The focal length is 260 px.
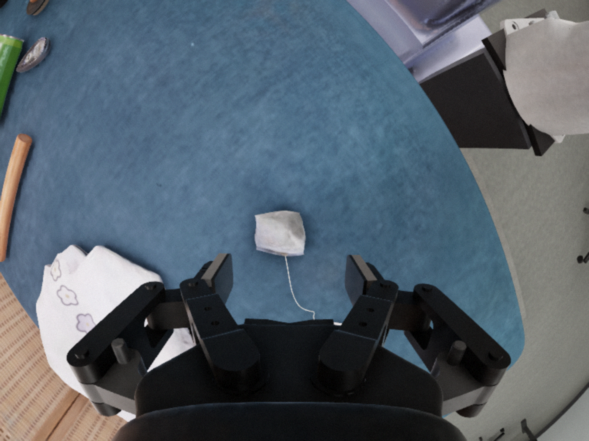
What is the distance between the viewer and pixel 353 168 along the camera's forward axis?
24.9cm

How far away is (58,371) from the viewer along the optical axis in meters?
0.201

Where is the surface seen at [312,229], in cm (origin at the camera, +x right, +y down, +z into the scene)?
(1.8, 0.9, 26.2)

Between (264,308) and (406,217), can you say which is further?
(264,308)

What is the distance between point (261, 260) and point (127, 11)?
34.0 cm

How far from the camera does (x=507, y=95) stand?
22.9 cm

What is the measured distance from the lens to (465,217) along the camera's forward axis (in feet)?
0.863

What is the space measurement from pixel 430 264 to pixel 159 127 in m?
0.333

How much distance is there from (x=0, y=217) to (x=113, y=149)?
0.874ft

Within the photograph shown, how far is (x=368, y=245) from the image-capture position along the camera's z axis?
26.8 cm

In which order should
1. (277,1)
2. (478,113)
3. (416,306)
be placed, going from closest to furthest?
(416,306) < (277,1) < (478,113)

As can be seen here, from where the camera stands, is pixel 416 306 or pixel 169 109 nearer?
pixel 416 306

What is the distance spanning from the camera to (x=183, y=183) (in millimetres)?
249

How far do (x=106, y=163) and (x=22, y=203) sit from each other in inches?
8.04

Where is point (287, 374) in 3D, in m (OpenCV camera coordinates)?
(-0.002, 0.040, 0.061)

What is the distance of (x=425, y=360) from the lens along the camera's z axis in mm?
87

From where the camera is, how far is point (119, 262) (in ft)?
0.815
